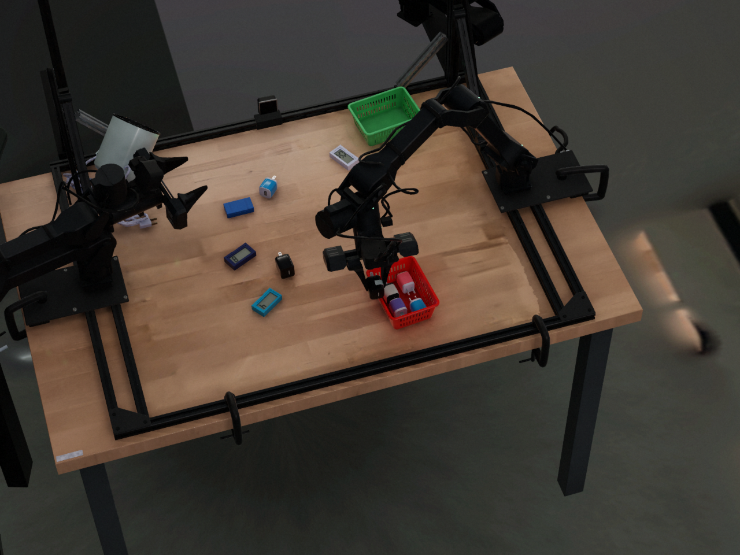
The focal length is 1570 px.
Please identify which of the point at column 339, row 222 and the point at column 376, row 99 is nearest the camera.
the point at column 339, row 222
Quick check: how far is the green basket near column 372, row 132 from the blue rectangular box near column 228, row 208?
1.3 ft
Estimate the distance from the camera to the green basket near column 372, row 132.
11.7 ft
